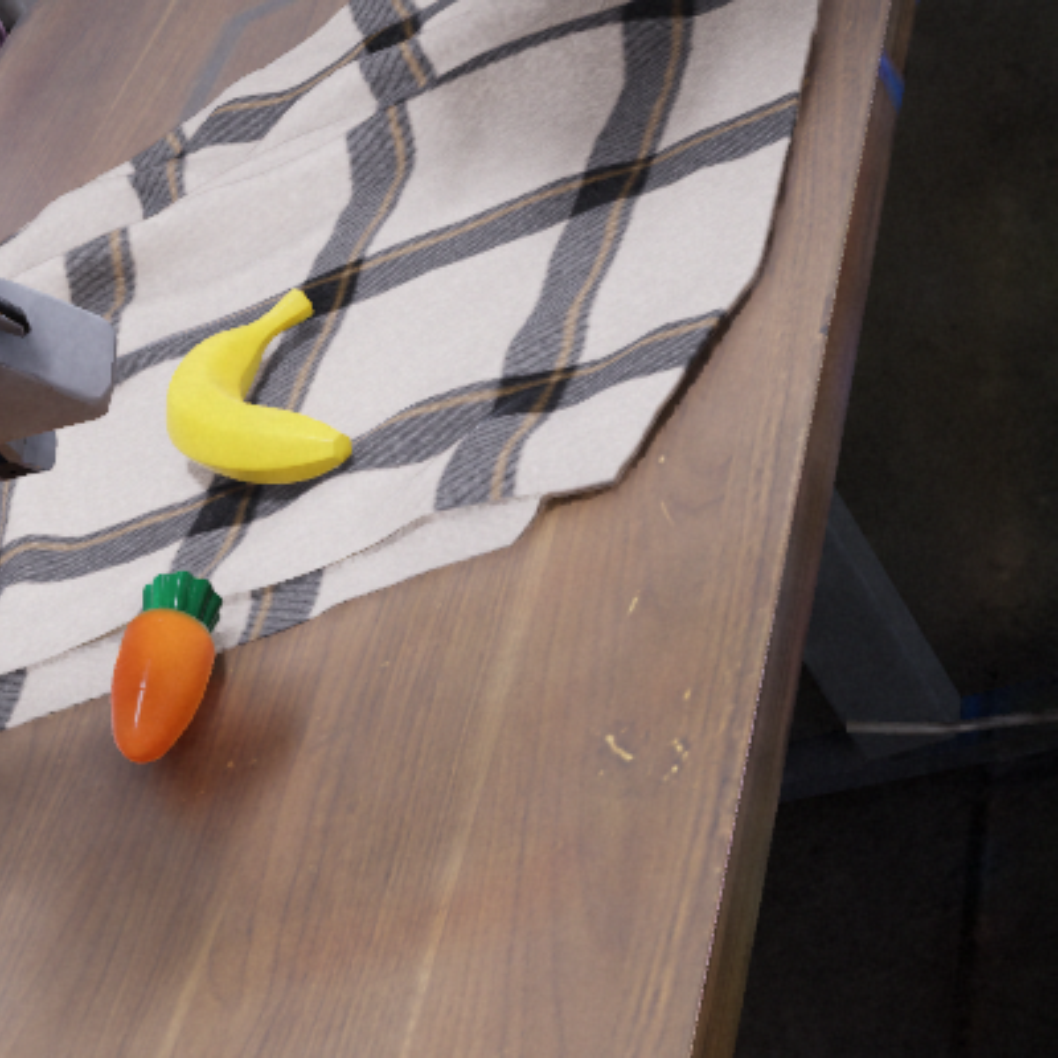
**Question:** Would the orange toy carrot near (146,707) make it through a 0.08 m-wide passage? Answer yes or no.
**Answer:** yes

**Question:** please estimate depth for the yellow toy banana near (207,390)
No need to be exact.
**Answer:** 1.4 m

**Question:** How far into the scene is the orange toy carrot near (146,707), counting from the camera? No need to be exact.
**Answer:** 1.2 m

